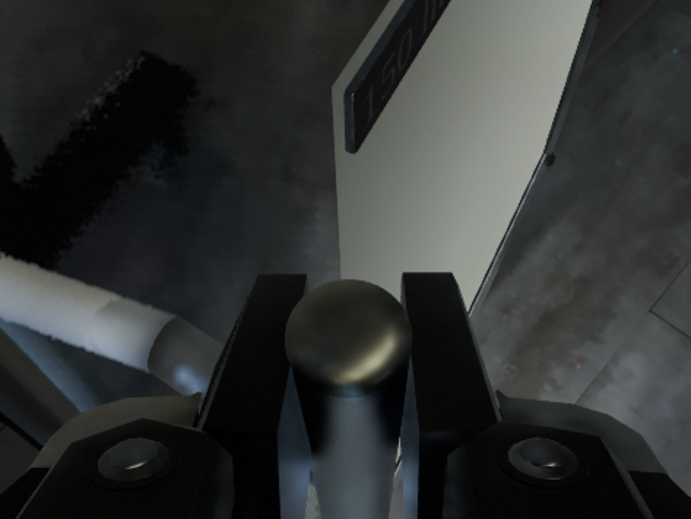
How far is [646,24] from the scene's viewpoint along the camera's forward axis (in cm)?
116.5

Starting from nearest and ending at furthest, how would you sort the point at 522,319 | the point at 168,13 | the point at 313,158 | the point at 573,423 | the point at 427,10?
the point at 573,423 → the point at 168,13 → the point at 313,158 → the point at 427,10 → the point at 522,319

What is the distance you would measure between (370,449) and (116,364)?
44 millimetres

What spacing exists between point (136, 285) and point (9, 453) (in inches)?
17.45

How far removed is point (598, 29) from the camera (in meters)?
0.926

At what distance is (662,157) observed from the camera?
1.043m

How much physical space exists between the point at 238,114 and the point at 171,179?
0.017 m

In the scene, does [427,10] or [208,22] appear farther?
[427,10]

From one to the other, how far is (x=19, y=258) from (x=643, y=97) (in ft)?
3.719

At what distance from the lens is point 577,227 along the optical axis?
3.254ft

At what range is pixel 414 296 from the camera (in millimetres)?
83

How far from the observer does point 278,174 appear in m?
0.139

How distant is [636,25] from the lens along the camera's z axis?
116.4 cm

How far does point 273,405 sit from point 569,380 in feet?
2.878

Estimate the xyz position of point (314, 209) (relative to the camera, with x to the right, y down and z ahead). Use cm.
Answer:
(-0.6, -1.0, 16.6)

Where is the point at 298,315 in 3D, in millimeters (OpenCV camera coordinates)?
(-4, 5, 72)

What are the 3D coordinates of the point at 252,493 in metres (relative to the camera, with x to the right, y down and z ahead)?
(-0.007, 0.017, 0.058)

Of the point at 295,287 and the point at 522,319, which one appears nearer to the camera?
the point at 295,287

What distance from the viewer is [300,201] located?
0.509ft

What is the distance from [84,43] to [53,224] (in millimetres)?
20

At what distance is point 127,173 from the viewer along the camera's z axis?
0.094m

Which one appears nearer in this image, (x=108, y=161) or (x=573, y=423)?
(x=573, y=423)

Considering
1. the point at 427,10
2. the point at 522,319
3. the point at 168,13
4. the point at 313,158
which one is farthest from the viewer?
the point at 522,319
